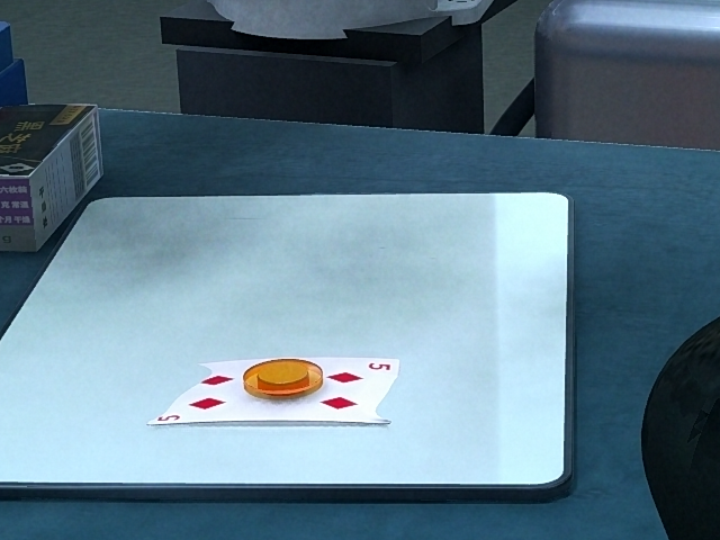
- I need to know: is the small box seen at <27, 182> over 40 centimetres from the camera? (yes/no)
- yes
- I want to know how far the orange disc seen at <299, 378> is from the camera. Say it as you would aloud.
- seventy-eight centimetres
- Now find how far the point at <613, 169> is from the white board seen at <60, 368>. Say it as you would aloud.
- thirty-three centimetres
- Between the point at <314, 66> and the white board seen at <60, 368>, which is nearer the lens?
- the white board seen at <60, 368>
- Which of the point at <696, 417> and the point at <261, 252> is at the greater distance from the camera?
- the point at <261, 252>
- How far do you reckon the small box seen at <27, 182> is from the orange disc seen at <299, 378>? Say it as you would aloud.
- twenty-two centimetres
